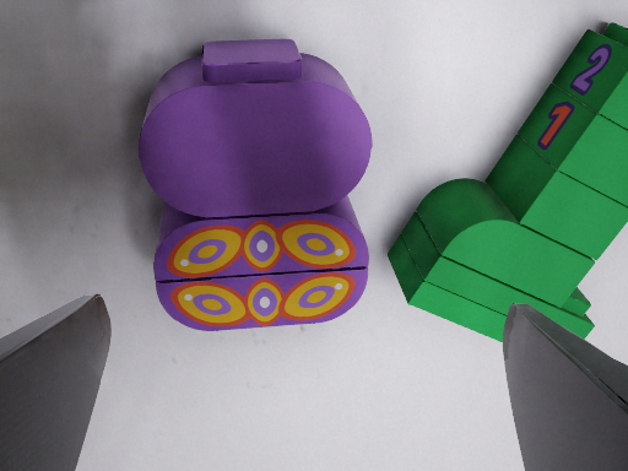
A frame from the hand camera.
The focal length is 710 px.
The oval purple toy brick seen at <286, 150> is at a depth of 19 centimeters.
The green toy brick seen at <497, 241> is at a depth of 22 centimeters.
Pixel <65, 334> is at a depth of 13 centimeters.
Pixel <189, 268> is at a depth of 21 centimeters.
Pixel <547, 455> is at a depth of 12 centimeters.
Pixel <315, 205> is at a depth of 20 centimeters.
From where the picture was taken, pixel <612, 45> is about 21 centimeters away.
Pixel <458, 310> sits 23 centimeters from the camera.
